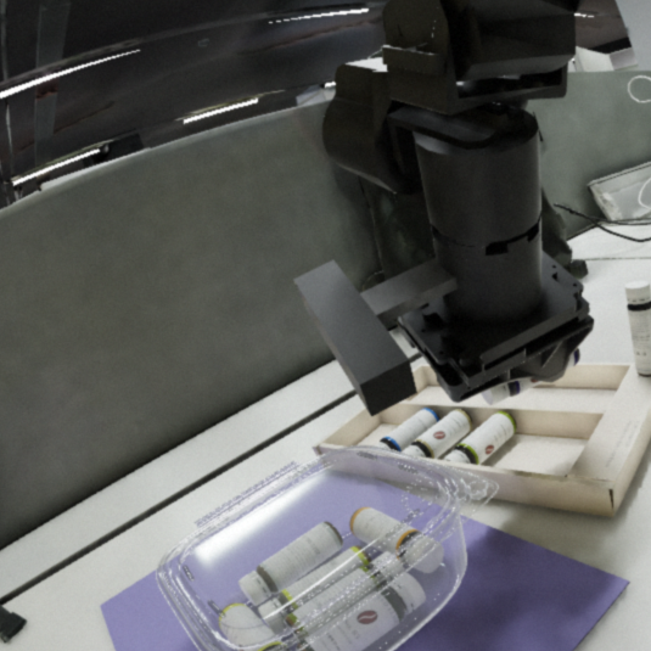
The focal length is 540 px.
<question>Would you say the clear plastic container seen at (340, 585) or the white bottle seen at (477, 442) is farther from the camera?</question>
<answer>white bottle</answer>
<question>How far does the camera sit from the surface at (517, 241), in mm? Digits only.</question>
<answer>244</answer>
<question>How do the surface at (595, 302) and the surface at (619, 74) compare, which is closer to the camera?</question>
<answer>surface at (595, 302)</answer>
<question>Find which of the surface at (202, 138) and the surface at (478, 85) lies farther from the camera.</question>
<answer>surface at (202, 138)</answer>
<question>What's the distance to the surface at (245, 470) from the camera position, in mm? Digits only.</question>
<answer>572</answer>
